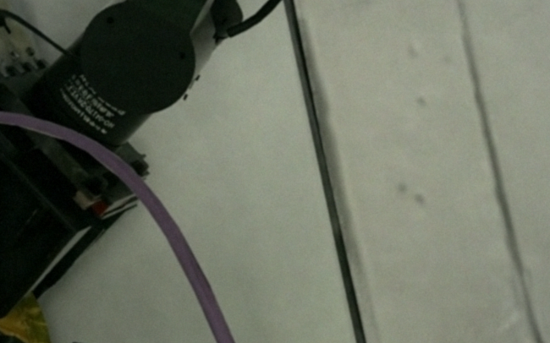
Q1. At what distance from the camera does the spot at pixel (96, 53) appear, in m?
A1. 1.04

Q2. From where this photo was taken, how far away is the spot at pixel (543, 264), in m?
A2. 1.24

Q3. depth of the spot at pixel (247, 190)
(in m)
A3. 1.24

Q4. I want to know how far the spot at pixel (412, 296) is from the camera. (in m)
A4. 1.22

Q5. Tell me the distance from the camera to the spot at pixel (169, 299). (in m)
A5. 1.21

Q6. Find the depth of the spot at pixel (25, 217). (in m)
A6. 1.14

